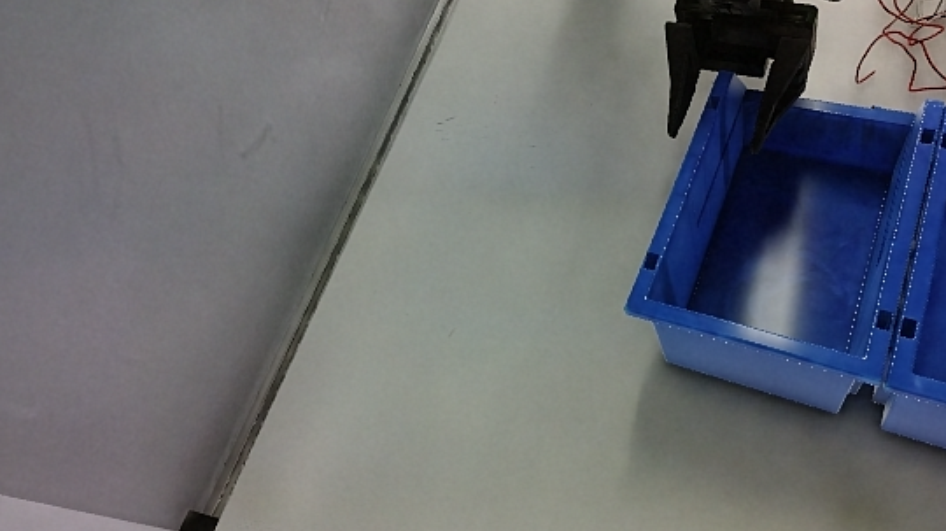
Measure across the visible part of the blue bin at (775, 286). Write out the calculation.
Actual size: about 23.2 cm
Edge pixels: (743, 385), (808, 98)
Size in the image = sqrt((808 - 743)^2 + (385 - 98)^2) = 294 px
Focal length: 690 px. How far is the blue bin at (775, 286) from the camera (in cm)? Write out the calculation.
Distance from the camera = focal length * actual size / size in the image = 690 * 23.2 / 294 = 54.4 cm
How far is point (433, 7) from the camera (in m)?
0.846
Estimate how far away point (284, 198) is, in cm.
63.5
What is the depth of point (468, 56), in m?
0.744
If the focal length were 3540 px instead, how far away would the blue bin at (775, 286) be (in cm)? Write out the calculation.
Distance from the camera = focal length * actual size / size in the image = 3540 * 23.2 / 294 = 279.3 cm
